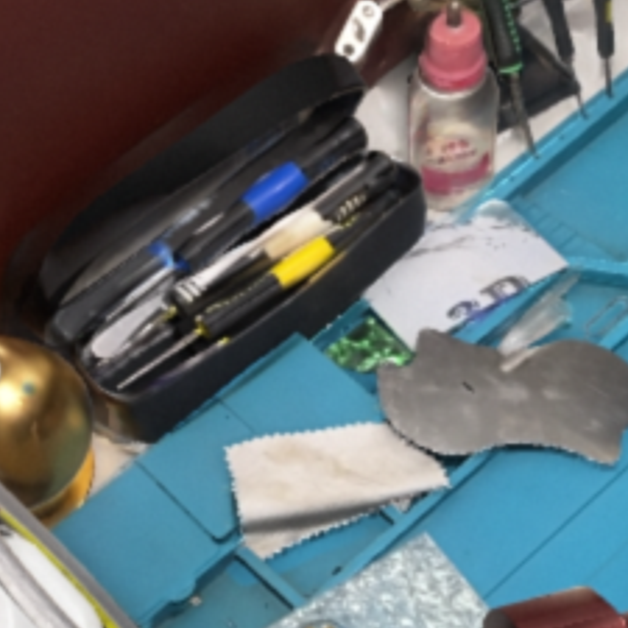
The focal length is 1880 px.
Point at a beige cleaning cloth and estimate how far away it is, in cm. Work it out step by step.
Pixel: (327, 464)
Edges: (237, 503), (426, 452)
Size in the image = √((426 − 237)² + (503 − 452)²) = 196 px
True size ≈ 7.4 cm
Depth = focal length × true size / size in the image = 1880 × 7.4 / 196 = 71.0 cm
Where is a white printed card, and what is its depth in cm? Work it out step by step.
Pixel: (506, 263)
Edges: (379, 316), (534, 229)
Size in the image = √((534 − 379)² + (316 − 229)²) = 178 px
True size ≈ 7.2 cm
Depth = focal length × true size / size in the image = 1880 × 7.2 / 178 = 76.0 cm
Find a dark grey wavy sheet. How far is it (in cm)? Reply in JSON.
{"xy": [554, 397], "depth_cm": 68.9}
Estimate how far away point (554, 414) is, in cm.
68.5
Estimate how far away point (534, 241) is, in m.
0.728
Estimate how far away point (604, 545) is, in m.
0.657
